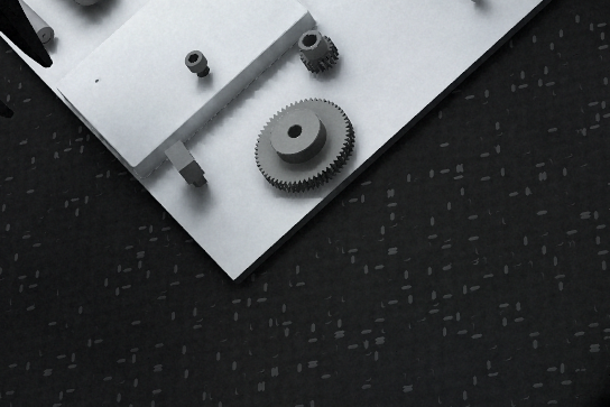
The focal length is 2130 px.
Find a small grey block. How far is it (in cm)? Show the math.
Pixel: (185, 168)
Opposite edges: (171, 145), (202, 186)
Size in the image = sqrt((202 - 171)^2 + (186 - 145)^2) = 51 px
True size ≈ 3.2 cm
Depth = focal length * true size / size in the image = 2130 * 3.2 / 51 = 133.6 cm
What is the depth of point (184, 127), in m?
1.347
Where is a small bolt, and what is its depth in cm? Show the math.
Pixel: (193, 62)
Opposite edges: (189, 52), (206, 75)
Size in the image = sqrt((206 - 189)^2 + (75 - 52)^2) = 29 px
True size ≈ 1.8 cm
Depth = focal length * true size / size in the image = 2130 * 1.8 / 29 = 132.2 cm
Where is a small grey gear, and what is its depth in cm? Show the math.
Pixel: (314, 46)
Opposite edges: (305, 33), (328, 68)
Size in the image = sqrt((328 - 305)^2 + (68 - 33)^2) = 42 px
True size ≈ 2.7 cm
Depth = focal length * true size / size in the image = 2130 * 2.7 / 42 = 136.9 cm
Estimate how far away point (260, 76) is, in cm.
135.9
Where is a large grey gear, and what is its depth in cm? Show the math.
Pixel: (303, 157)
Opposite edges: (263, 176), (345, 114)
Size in the image = sqrt((345 - 263)^2 + (176 - 114)^2) = 103 px
True size ≈ 6.3 cm
Depth = focal length * true size / size in the image = 2130 * 6.3 / 103 = 130.3 cm
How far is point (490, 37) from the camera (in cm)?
129.8
